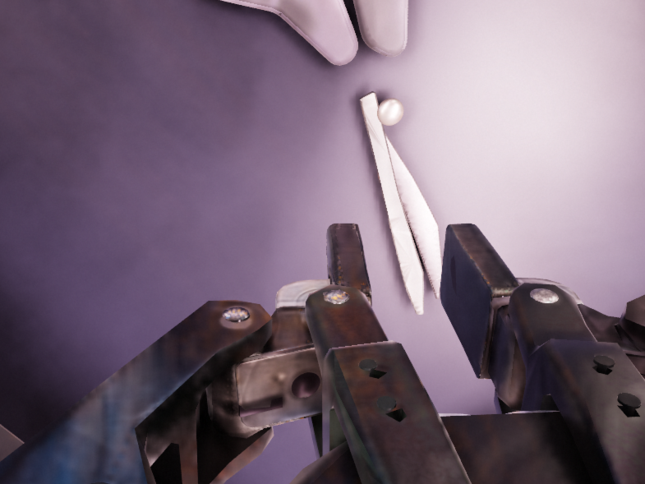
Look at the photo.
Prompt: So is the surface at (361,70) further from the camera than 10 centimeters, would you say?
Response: Yes

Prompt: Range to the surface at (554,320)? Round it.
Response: 11 centimeters

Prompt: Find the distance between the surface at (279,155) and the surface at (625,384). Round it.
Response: 17 centimeters

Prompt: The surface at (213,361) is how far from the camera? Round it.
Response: 10 centimeters

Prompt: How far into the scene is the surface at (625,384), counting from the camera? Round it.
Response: 9 centimeters

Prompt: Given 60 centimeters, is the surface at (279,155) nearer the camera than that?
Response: Yes

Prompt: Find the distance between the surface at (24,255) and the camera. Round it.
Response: 24 centimeters

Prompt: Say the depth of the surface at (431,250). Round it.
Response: 25 centimeters

